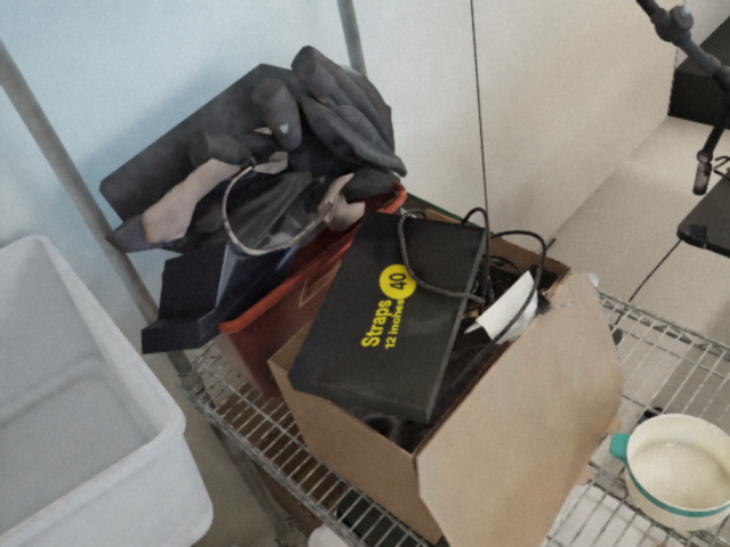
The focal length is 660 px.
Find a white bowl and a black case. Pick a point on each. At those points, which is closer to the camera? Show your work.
White bowl: pixel (678, 462), depth ≈ 82.0 cm
Black case: pixel (375, 312), depth ≈ 74.3 cm
Depths: 74.3 < 82.0
Closer: black case
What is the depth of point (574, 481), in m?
0.824
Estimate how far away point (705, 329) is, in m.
1.806
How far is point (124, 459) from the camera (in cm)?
60.6
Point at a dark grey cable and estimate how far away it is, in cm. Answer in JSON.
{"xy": [402, 239], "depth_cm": 79.3}
